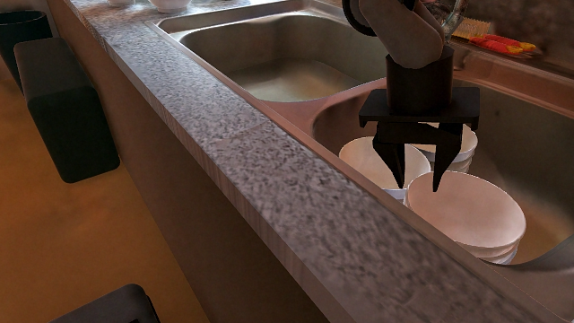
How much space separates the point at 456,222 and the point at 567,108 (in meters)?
0.251

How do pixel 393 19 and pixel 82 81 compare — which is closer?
pixel 393 19

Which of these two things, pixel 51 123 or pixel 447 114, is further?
pixel 51 123

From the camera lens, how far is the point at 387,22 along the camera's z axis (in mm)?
272

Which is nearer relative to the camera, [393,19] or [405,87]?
[393,19]

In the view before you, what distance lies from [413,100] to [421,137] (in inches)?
1.43

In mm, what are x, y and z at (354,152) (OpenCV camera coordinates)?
(98, -14, 514)

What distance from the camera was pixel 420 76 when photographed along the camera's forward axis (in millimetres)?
296

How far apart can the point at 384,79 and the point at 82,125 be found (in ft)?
4.400

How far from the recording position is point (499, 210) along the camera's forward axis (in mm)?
393

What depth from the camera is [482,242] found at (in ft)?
1.274

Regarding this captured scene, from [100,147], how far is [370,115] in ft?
4.968

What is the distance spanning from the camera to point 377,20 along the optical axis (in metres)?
0.273

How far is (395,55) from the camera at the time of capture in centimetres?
29.2

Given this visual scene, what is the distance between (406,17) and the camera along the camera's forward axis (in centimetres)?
27.1

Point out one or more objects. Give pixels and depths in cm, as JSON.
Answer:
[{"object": "scrub brush", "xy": [464, 38], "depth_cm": 62.5}, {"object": "dark bin", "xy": [74, 110], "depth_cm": 141.7}]

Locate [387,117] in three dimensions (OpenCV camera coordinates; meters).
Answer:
(0.091, -0.040, 0.323)

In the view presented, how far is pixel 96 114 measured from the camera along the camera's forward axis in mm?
1472
